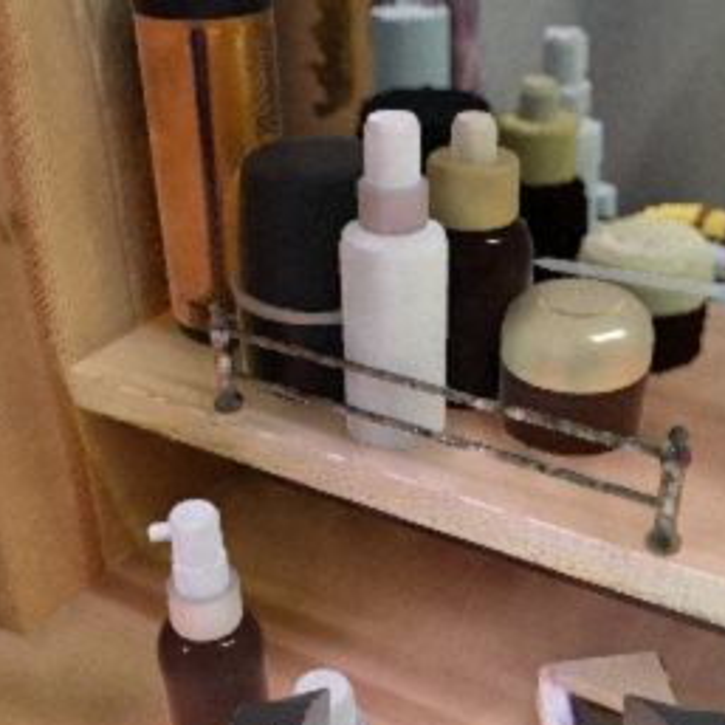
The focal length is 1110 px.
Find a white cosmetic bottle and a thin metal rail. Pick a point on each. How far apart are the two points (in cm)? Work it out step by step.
White cosmetic bottle: pixel (410, 277), depth: about 34.0 cm
Thin metal rail: pixel (669, 480), depth: about 31.4 cm
Gap across the image: about 9.6 cm
Depth gap = 34.0 - 31.4 = 2.6 cm
Distance = sqrt(gap across the image^2 + depth gap^2) = sqrt(9.6^2 + 2.6^2) = 9.9 cm
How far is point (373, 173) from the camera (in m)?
0.332
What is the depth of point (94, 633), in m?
0.449
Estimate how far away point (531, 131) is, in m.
0.379
